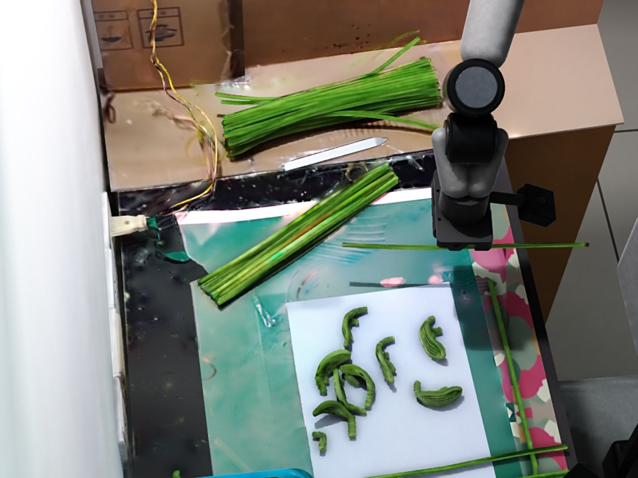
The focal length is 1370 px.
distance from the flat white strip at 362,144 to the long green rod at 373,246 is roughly 21cm
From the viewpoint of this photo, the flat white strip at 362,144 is 186cm away.
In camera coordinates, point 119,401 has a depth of 161cm.
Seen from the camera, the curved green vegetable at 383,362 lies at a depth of 167cm.
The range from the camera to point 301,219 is 179cm.
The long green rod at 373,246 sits 170cm from the camera.
